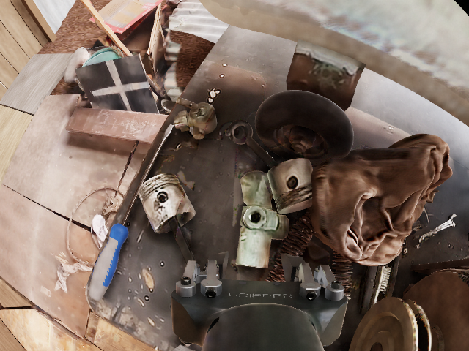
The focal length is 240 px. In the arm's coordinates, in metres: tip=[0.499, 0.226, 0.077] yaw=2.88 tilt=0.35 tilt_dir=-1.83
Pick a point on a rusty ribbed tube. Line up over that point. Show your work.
Rusty ribbed tube: at (296, 235)
Spot straight below the gripper: (254, 254)
Error right in the image ≈ 0.046 m
Error up in the image ≈ 0.022 m
Image right, in the arm's axes = (cos(yaw), sin(yaw)) = (cos(2.88), sin(2.88)) = (-0.966, 0.259)
Image up, in the arm's axes = (-sin(yaw), cos(yaw)) = (-0.259, -0.966)
Move = error right × image right + error up × image up = 0.046 × (-0.966, 0.259) + 0.022 × (-0.259, -0.966) = (-0.050, -0.009) m
Target = tip + move = (0.499, 0.226) + (-0.050, -0.009) = (0.449, 0.217) m
Distance to move = √((-0.050)² + (-0.009)²) = 0.051 m
Already lined up (within 0.02 m)? 0.051 ≥ 0.02, so no
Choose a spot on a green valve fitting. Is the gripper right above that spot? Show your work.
Green valve fitting: at (270, 227)
Spot straight below the gripper: (254, 254)
Error right in the image ≈ 0.015 m
Error up in the image ≈ 0.029 m
Image right, in the arm's axes = (cos(yaw), sin(yaw)) = (cos(2.88), sin(2.88)) = (-0.966, 0.259)
Image up, in the arm's axes = (-sin(yaw), cos(yaw)) = (-0.259, -0.966)
Move = error right × image right + error up × image up = 0.015 × (-0.966, 0.259) + 0.029 × (-0.259, -0.966) = (-0.022, -0.024) m
Target = tip + move = (0.499, 0.226) + (-0.022, -0.024) = (0.477, 0.202) m
Distance to move = √((-0.022)² + (-0.024)²) = 0.033 m
Lined up (within 0.02 m)? 0.033 ≥ 0.02, so no
